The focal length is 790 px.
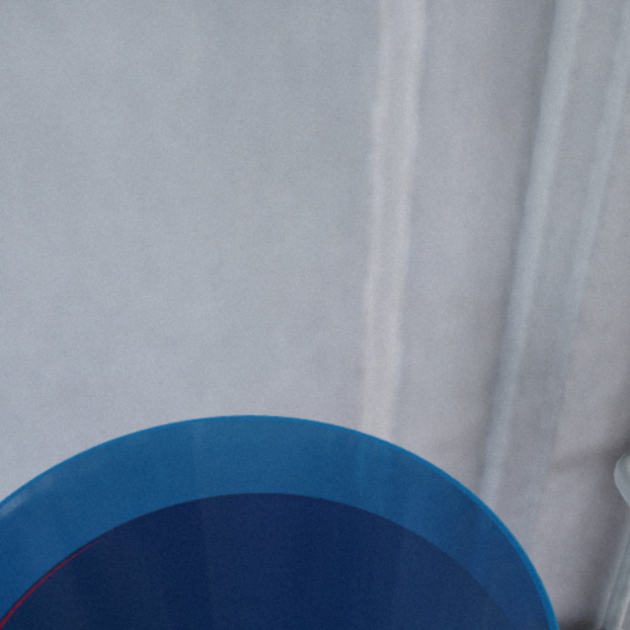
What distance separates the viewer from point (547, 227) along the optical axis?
158mm

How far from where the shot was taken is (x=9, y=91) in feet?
0.406

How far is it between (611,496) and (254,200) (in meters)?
0.119

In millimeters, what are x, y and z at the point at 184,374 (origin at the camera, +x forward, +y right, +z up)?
(157, -26, -12)

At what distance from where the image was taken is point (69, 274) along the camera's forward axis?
0.141m

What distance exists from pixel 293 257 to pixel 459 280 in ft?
0.125

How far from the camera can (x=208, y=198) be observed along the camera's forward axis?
139mm

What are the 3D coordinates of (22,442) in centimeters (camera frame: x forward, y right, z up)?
(15.7, -5.9, -2.6)

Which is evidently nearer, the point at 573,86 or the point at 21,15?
the point at 21,15

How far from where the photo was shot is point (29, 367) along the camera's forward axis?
14.9 cm

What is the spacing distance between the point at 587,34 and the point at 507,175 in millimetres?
28

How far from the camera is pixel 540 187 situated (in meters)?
0.156

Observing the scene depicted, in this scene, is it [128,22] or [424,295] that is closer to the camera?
[128,22]

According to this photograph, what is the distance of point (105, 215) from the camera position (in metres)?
0.137

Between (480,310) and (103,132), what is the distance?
0.284ft

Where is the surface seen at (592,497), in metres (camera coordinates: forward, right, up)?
(0.195, 0.068, -0.045)

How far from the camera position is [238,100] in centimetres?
13.2

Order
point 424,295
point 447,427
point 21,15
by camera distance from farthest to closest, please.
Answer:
point 447,427
point 424,295
point 21,15

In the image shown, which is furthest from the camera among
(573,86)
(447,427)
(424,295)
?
(447,427)

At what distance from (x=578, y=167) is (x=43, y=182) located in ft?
0.320

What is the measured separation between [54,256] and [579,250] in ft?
0.331

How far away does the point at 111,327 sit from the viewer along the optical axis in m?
0.148
